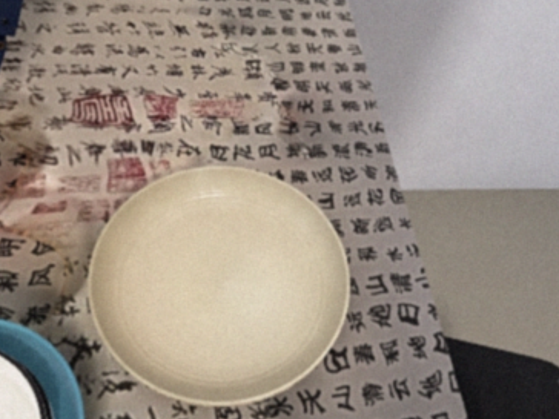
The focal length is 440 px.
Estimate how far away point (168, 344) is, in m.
0.328
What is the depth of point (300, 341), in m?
0.341
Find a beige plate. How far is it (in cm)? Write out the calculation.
Pixel: (244, 278)
Endpoints: (87, 285), (349, 285)
Size in the image = 349 - 87 = 262 px
Real size ~ 19.5 cm
Distance from the camera = focal length * real size / size in the image = 440 * 19.5 / 262 = 32.7 cm
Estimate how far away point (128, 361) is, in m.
0.299
